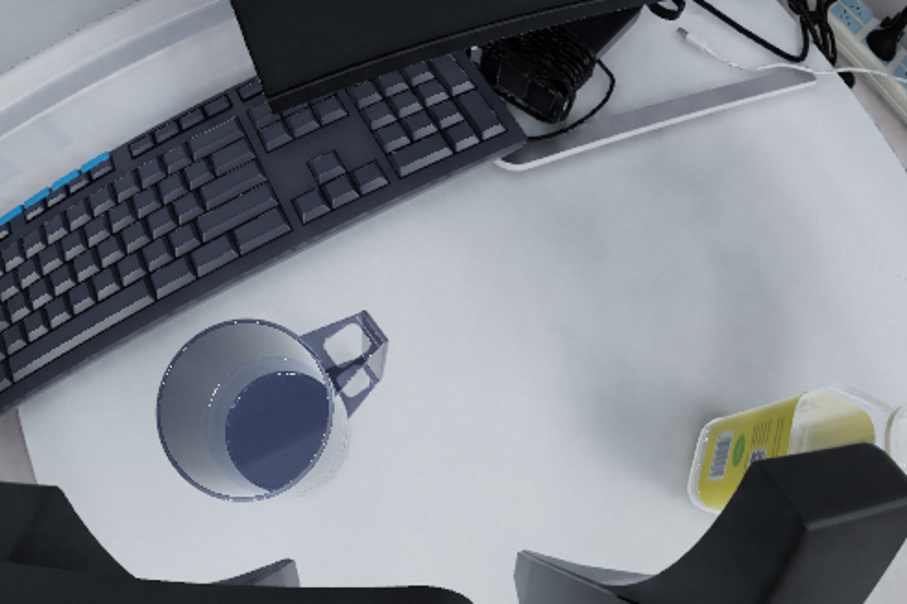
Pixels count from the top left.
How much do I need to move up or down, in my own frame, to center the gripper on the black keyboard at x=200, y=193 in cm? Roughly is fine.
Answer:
up by 5 centimetres
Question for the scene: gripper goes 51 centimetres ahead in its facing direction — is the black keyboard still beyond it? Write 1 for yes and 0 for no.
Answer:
0
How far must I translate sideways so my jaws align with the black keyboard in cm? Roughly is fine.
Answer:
left by 12 centimetres
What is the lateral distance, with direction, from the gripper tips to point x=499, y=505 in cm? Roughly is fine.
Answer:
right by 6 centimetres
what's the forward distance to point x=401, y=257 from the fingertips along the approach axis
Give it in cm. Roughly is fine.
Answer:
22 centimetres
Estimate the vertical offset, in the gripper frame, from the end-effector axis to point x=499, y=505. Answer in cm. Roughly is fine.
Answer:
down by 10 centimetres
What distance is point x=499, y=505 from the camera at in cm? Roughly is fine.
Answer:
31 centimetres
